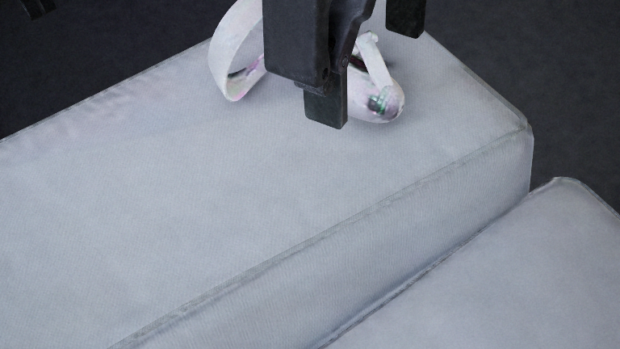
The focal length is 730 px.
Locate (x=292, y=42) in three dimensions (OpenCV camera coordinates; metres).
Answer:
(-0.007, -0.055, 0.305)

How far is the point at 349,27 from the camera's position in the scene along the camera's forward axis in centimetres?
32.4

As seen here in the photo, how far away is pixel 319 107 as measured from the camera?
1.187 ft

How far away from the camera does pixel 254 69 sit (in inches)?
23.43

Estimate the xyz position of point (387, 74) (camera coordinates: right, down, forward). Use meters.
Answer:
(0.056, -0.072, 0.527)

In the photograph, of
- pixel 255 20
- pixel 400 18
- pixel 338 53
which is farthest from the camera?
pixel 255 20

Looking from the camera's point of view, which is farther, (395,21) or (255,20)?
(255,20)

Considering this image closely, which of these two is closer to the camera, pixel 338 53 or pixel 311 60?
pixel 311 60

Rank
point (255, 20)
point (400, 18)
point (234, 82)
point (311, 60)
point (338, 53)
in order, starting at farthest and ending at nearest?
1. point (234, 82)
2. point (255, 20)
3. point (400, 18)
4. point (338, 53)
5. point (311, 60)

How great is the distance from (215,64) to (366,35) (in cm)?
11.1

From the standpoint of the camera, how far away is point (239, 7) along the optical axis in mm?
522

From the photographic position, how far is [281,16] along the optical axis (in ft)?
0.987

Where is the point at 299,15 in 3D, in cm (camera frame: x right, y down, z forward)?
(-0.4, -6.4, 29.5)

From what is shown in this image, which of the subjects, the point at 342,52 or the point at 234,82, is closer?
the point at 342,52

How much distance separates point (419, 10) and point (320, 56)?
11.9 cm

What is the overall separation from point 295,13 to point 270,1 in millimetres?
13

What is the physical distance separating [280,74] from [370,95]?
212 millimetres

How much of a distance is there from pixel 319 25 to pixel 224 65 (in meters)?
0.240

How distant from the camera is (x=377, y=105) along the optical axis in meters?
0.525

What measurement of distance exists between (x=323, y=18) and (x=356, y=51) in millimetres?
260

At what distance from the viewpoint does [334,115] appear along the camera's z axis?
359 mm

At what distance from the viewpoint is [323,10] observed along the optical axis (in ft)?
0.966

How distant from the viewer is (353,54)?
54.6 centimetres
